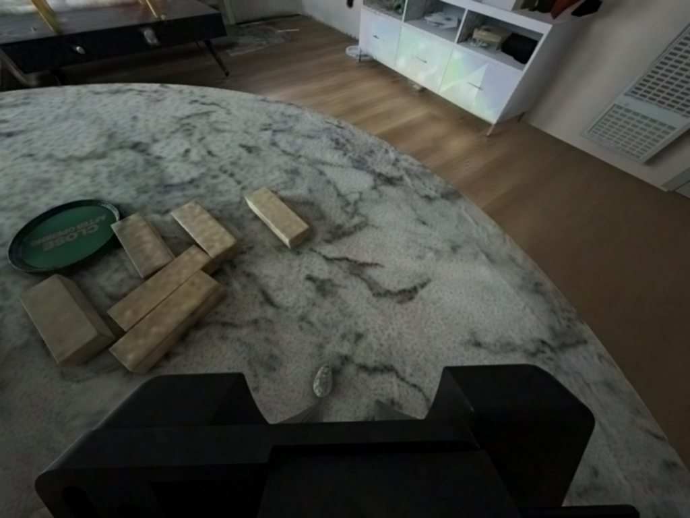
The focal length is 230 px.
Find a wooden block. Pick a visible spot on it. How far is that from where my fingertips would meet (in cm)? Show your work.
Where the fingertips would meet: pixel (348, 406), depth ~ 13.8 cm
Wooden block: pixel (174, 318), depth ~ 16.7 cm
Forward = object depth - fingertip depth = 16.7 - 13.8 = 2.9 cm
Right of the fingertips ~ -12.8 cm
Down from the fingertips ~ -4.7 cm
Distance = sqrt(forward**2 + right**2 + down**2) = sqrt(2.9**2 + (-12.8)**2 + (-4.7)**2) = 13.9 cm
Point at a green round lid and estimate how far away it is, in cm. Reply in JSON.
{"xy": [90, 236], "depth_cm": 21.3}
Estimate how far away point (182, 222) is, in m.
0.21
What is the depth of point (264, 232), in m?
0.23
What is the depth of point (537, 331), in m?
0.19
